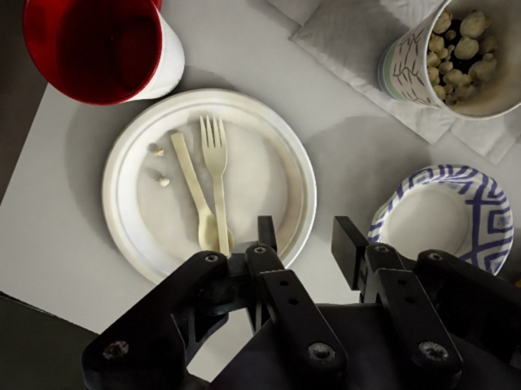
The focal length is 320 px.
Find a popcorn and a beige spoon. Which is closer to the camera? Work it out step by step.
Popcorn: at (476, 25), depth ≈ 23.5 cm
Beige spoon: at (212, 238), depth ≈ 35.6 cm
Compare the depths: 23.5 < 35.6
Closer: popcorn
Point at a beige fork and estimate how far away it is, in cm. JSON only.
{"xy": [216, 156], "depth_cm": 33.1}
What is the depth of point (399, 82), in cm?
26.3
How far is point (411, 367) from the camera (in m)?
0.071
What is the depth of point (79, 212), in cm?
34.9
